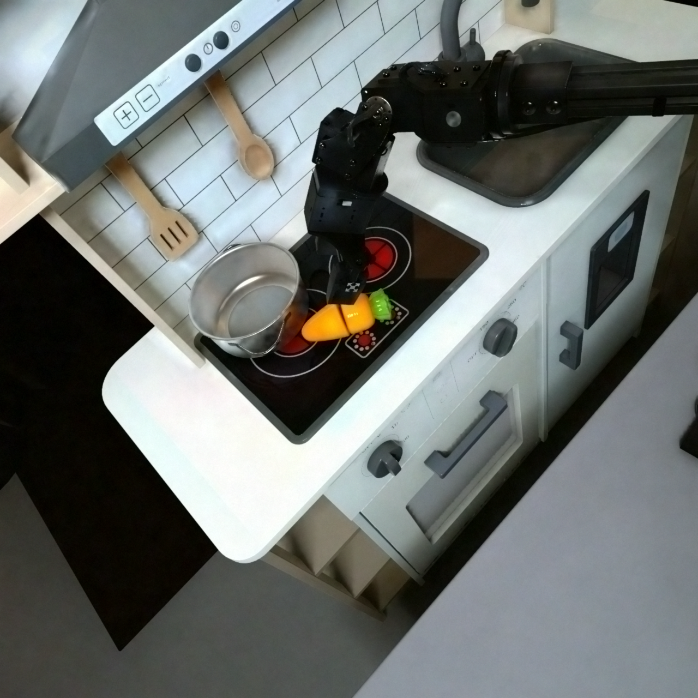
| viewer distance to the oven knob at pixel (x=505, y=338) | 60.7 cm |
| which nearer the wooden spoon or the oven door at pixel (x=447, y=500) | the wooden spoon |
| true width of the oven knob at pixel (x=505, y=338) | 3.1 cm |
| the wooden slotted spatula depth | 55.8 cm |
